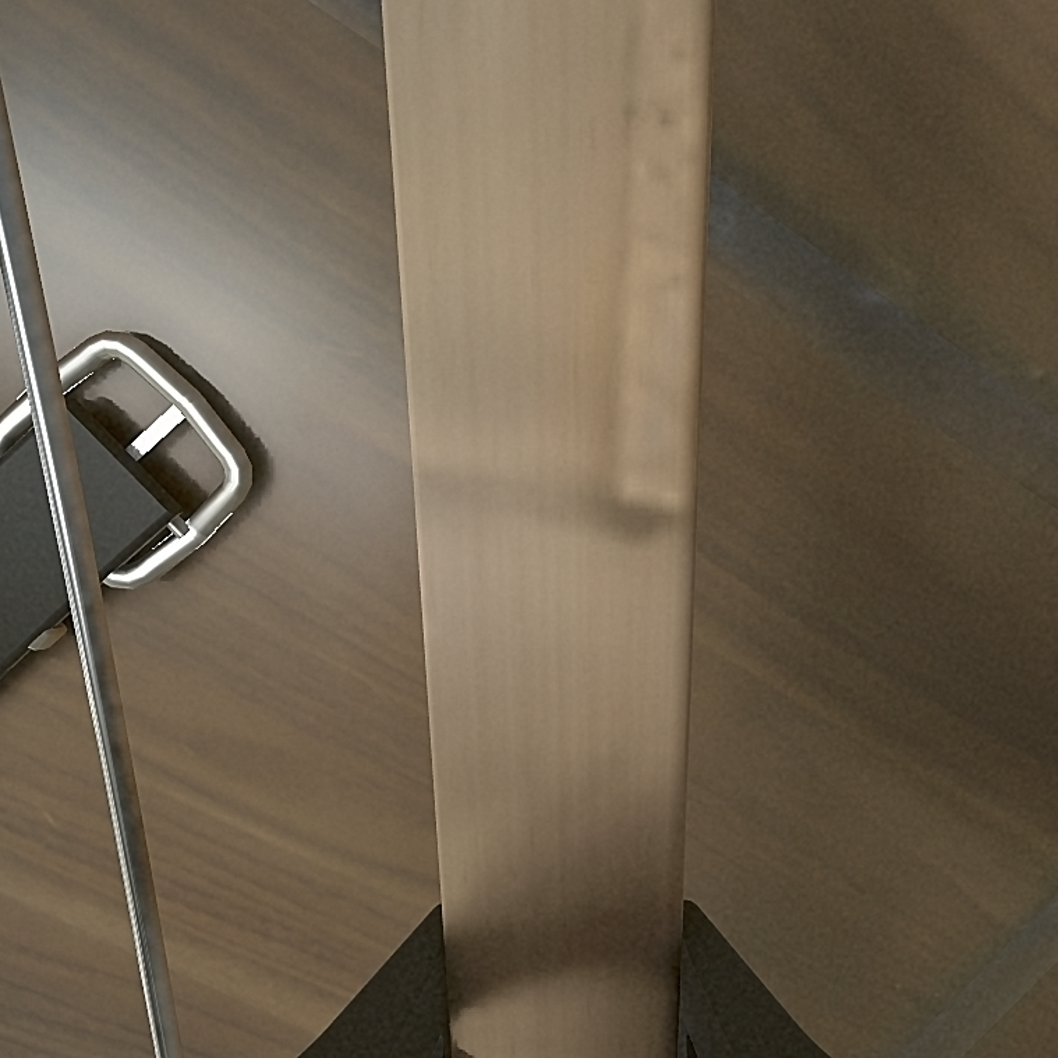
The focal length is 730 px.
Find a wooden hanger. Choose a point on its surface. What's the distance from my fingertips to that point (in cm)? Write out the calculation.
Where the fingertips would meet: at (566, 940), depth ~ 9.9 cm
Wooden hanger: at (566, 272), depth ~ 6.5 cm
Ahead = object depth - fingertip depth = 6.5 - 9.9 = -3.4 cm
Right of the fingertips ~ 0.1 cm
Down from the fingertips ~ -7.9 cm
Distance = sqrt(ahead**2 + right**2 + down**2) = sqrt((-3.4)**2 + 0.1**2 + (-7.9)**2) = 8.6 cm
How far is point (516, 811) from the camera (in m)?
0.08
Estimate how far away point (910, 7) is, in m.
0.15
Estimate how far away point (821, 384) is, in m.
0.18
